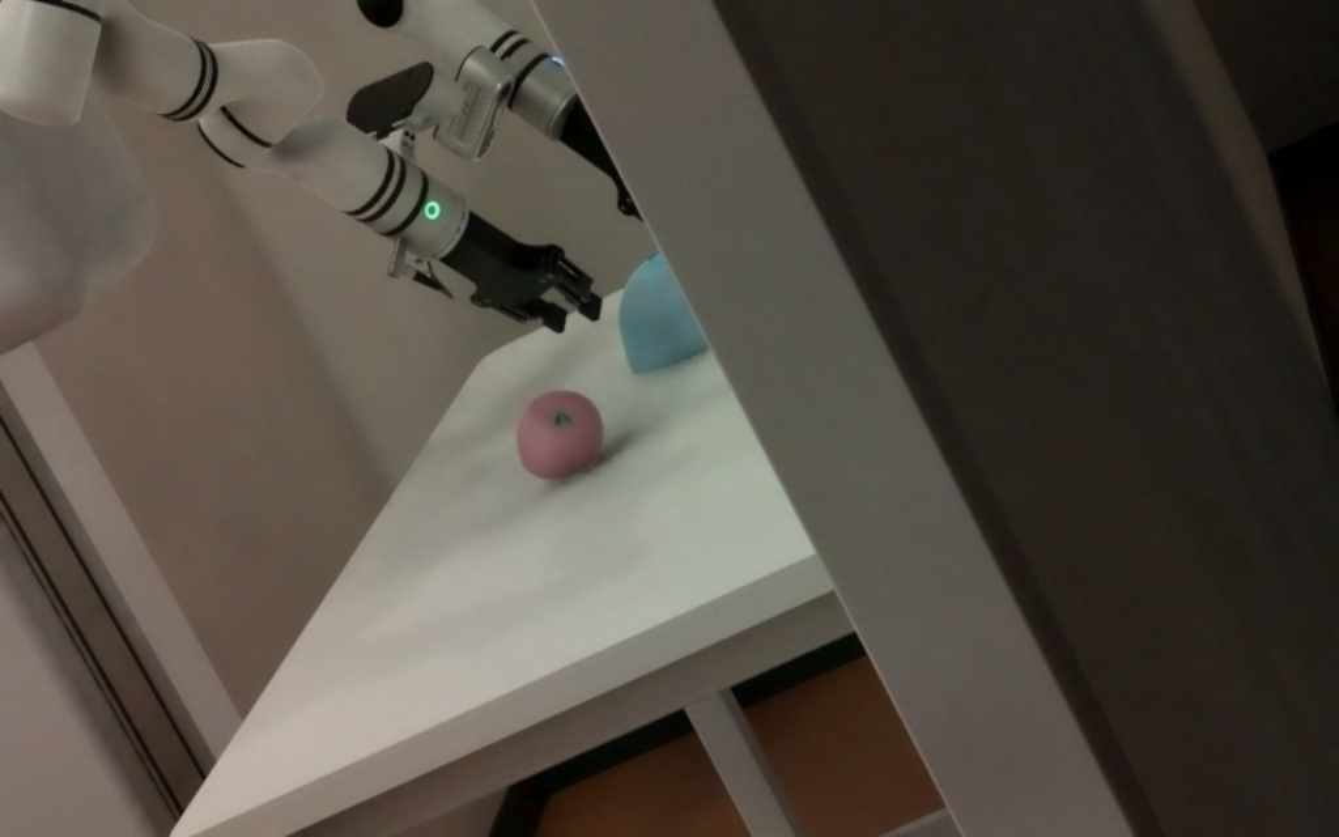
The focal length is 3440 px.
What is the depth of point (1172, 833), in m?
1.40
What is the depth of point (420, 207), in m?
2.53
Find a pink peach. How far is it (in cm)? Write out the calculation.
Location: (556, 420)
Edge pixels: (560, 389), (560, 479)
Size in the image = 479 - 389 = 90 px
Physical size ≈ 6.7 cm
Depth = focal length · physical size / size in the image = 3440 · 6.7 / 90 = 256.1 cm
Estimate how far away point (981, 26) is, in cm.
211.5
